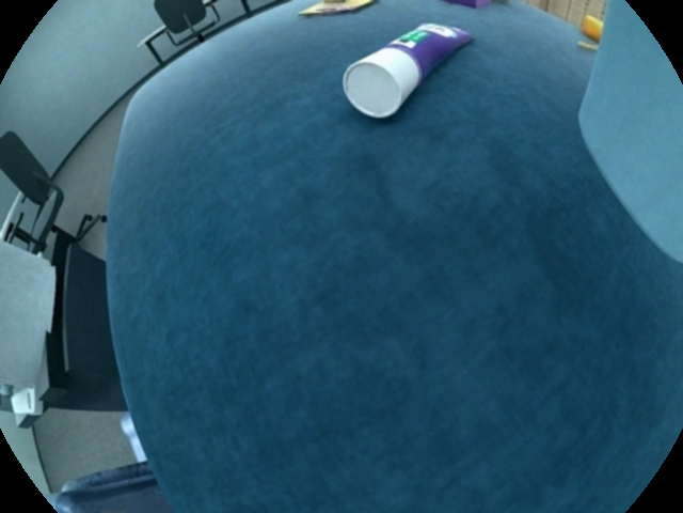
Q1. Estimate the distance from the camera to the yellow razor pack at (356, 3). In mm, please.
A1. 242mm.

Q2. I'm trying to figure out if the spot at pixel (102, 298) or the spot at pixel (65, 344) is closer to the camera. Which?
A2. The spot at pixel (65, 344).

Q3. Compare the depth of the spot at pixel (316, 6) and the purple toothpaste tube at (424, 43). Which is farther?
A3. The spot at pixel (316, 6).

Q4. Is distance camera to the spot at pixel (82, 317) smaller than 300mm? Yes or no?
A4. Yes.

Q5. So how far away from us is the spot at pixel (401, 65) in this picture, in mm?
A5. 105mm.

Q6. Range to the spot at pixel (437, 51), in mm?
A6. 126mm.

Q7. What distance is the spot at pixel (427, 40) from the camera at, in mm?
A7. 119mm.

